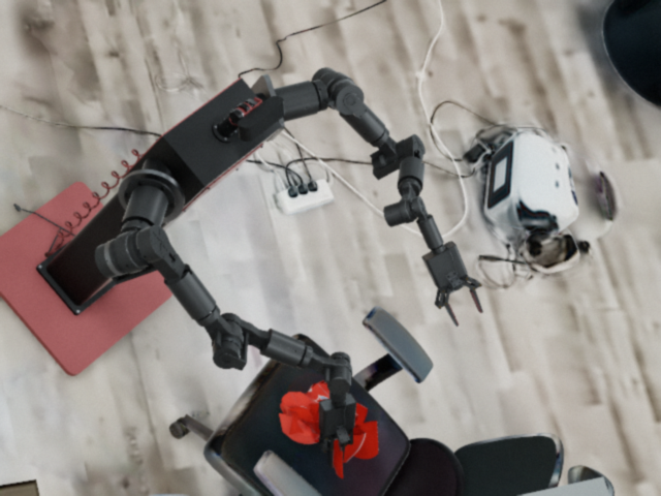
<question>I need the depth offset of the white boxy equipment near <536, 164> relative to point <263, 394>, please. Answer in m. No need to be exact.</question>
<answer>1.2 meters.</answer>
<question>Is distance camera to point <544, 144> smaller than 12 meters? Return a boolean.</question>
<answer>True</answer>
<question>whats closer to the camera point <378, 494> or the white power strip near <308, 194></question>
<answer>Point <378, 494>.</answer>
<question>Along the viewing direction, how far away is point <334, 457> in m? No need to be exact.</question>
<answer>4.3 meters.</answer>
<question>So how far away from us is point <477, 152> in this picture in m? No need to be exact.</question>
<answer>5.8 meters.</answer>
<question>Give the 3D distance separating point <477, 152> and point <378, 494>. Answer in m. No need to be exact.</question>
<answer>1.7 meters.</answer>
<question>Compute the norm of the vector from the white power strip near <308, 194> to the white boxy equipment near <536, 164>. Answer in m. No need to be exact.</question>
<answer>0.9 meters.</answer>
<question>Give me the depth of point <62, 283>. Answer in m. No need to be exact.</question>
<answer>4.7 meters.</answer>
